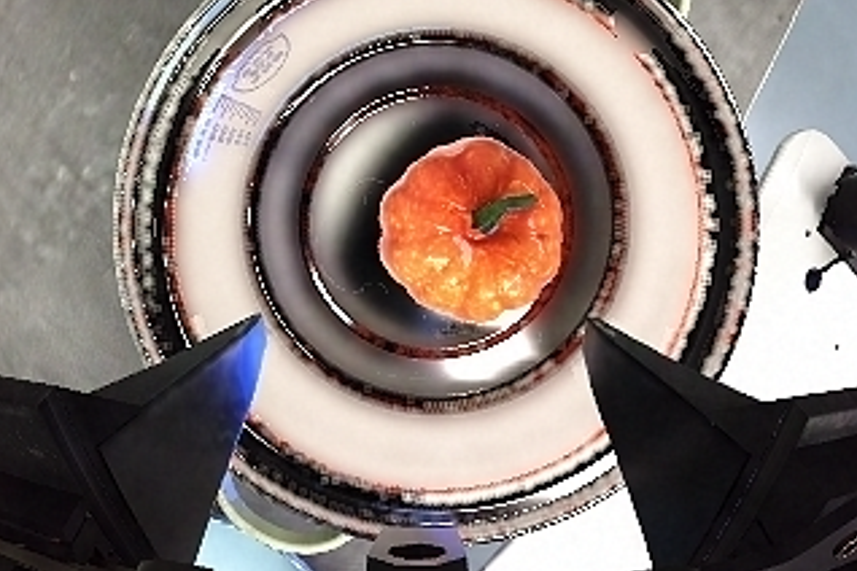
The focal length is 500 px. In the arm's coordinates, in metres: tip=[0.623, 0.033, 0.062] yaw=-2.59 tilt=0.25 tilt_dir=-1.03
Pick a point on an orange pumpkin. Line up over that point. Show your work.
Orange pumpkin: at (470, 195)
Spot straight below the gripper: (425, 289)
Gap right in the image ~ 0.017 m
Gap up in the image ~ 0.037 m
Image right, in the arm's axes = (cos(yaw), sin(yaw)) = (cos(-2.59), sin(-2.59)) = (-0.852, -0.524)
Image up, in the arm's axes = (-sin(yaw), cos(yaw)) = (0.524, -0.852)
Move = gap right * image right + gap up * image up = 0.017 * (-0.852, -0.524) + 0.037 * (0.524, -0.852) = (0.005, -0.040) m
Target = tip + move = (0.623, 0.033) + (0.005, -0.040) = (0.628, -0.007) m
Length of the move = sqrt(0.005**2 + (-0.040)**2) = 0.040 m
Lined up before moving (within 0.02 m)? 0.040 >= 0.02, so no
